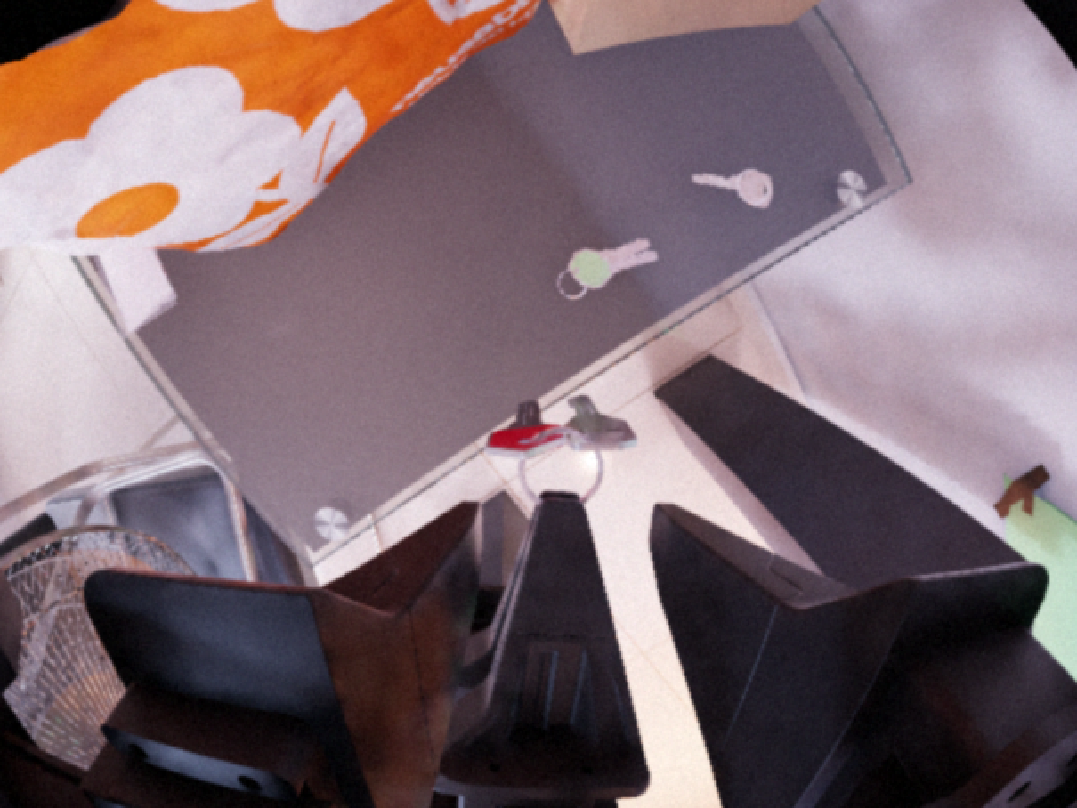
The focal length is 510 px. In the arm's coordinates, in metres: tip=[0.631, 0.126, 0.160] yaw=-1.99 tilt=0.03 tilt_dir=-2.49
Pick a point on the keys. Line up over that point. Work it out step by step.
Keys: at (600, 433)
Going straight down, the gripper lands at: (528, 346)
Offset right in the image: about 0.011 m
Offset up in the image: about 0.012 m (measured parallel to the ground, though from here the point appears below the landing spot)
Image right, in the arm's axes = (cos(yaw), sin(yaw)) = (cos(-1.99), sin(-1.99)) = (-0.407, -0.913)
Image up, in the arm's axes = (-sin(yaw), cos(yaw)) = (0.913, -0.407)
Move = offset right * image right + offset up * image up = 0.011 * (-0.407, -0.913) + 0.012 * (0.913, -0.407) = (0.006, -0.015) m
Target = tip + move = (0.631, 0.126) + (0.006, -0.015) = (0.637, 0.111) m
Length of the move = sqrt(0.006^2 + (-0.015)^2) = 0.016 m
Already lined up (within 0.02 m)? 0.016 < 0.02, so yes
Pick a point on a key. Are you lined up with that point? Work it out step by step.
Key: at (750, 184)
Going straight down, the gripper lands at: (528, 346)
Offset right in the image: about 0.150 m
Offset up in the image: about 0.126 m
Image right, in the arm's axes = (cos(yaw), sin(yaw)) = (cos(-1.99), sin(-1.99)) = (-0.407, -0.913)
Image up, in the arm's axes = (-sin(yaw), cos(yaw)) = (0.913, -0.407)
Move = offset right * image right + offset up * image up = 0.150 * (-0.407, -0.913) + 0.126 * (0.913, -0.407) = (0.054, -0.188) m
Target = tip + move = (0.631, 0.126) + (0.054, -0.188) = (0.685, -0.062) m
Length of the move = sqrt(0.054^2 + (-0.188)^2) = 0.196 m
Lined up (within 0.02 m)? 0.196 >= 0.02, so no
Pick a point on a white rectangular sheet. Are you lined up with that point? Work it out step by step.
White rectangular sheet: at (137, 301)
Going straight down, the gripper lands at: (528, 346)
Offset right in the image: about -0.303 m
Offset up in the image: about 0.052 m
Image right, in the arm's axes = (cos(yaw), sin(yaw)) = (cos(-1.99), sin(-1.99)) = (-0.407, -0.913)
Image up, in the arm's axes = (-sin(yaw), cos(yaw)) = (0.913, -0.407)
Move = offset right * image right + offset up * image up = -0.303 * (-0.407, -0.913) + 0.052 * (0.913, -0.407) = (0.171, 0.255) m
Target = tip + move = (0.631, 0.126) + (0.171, 0.255) = (0.802, 0.381) m
Length of the move = sqrt(0.171^2 + 0.255^2) = 0.307 m
Lined up (within 0.02 m)? 0.307 >= 0.02, so no
